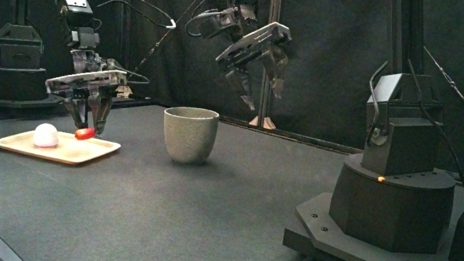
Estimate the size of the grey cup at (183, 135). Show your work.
Physical span ≈ 9.6 cm
Opposite edges: (165, 135), (216, 135)
Apparent span = 216 - 165 = 51 px
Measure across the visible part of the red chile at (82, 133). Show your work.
Physical span ≈ 3.6 cm
Opposite edges: (75, 135), (94, 132)
Apparent span = √((94 - 75)² + (135 - 132)²) = 19 px
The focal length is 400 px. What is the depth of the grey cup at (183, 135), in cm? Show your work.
Distance from the camera = focal length · physical span / apparent span = 400 · 9.6 / 51 = 75.3 cm
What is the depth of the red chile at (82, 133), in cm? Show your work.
Distance from the camera = focal length · physical span / apparent span = 400 · 3.6 / 19 = 75.8 cm
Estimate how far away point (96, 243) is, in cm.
46.8
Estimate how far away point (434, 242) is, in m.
0.431
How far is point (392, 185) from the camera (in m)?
0.433
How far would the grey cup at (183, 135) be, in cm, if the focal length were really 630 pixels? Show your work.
Distance from the camera = focal length · physical span / apparent span = 630 · 9.6 / 51 = 118.6 cm
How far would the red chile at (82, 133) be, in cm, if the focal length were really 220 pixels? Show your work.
Distance from the camera = focal length · physical span / apparent span = 220 · 3.6 / 19 = 41.7 cm
